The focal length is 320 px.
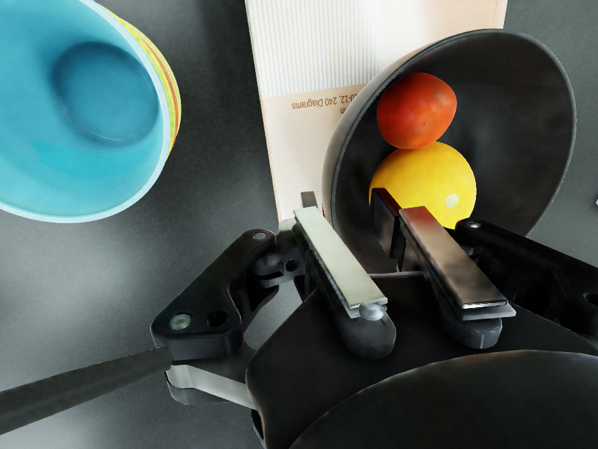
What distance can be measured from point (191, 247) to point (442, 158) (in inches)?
8.58

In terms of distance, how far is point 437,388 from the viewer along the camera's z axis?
0.133 feet

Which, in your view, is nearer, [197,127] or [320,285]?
[320,285]

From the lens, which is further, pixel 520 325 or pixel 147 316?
pixel 147 316

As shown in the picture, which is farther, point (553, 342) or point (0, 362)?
point (0, 362)

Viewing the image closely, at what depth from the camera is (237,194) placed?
0.279m

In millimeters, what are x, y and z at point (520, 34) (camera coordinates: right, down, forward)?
(116, -100, 172)

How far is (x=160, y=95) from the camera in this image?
0.106 metres

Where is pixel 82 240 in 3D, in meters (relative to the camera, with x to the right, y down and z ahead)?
(-0.182, 0.014, 0.258)

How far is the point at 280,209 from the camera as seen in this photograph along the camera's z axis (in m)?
0.250

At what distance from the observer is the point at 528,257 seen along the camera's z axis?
10.6 centimetres

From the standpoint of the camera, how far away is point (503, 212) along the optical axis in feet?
0.839

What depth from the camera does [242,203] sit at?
0.930 feet

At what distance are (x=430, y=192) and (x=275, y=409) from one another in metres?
0.179

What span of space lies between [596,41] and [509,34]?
23.4 centimetres

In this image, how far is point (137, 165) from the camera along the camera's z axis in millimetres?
146

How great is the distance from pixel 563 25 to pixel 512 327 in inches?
13.73

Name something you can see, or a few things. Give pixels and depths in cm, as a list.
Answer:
- red toy tomato (432,111): 19.0 cm
